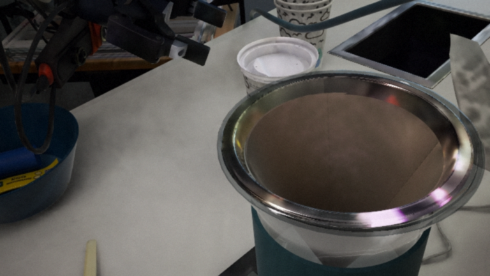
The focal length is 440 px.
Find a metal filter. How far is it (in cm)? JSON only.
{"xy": [344, 163], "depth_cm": 24.6}
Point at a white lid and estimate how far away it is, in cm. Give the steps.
Location: (288, 55)
Edge pixels: (237, 59), (317, 59)
Size in the image = 317 − 237 = 80 px
Actual size ≈ 9.3 cm
Distance from the camera = focal length × actual size / size in the image = 440 × 9.3 / 80 = 51.2 cm
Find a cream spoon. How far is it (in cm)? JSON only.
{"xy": [90, 253], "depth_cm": 45.5}
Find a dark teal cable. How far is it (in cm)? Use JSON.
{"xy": [348, 16], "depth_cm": 42.0}
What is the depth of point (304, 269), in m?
0.197
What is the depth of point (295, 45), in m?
0.533
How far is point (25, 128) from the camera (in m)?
0.579
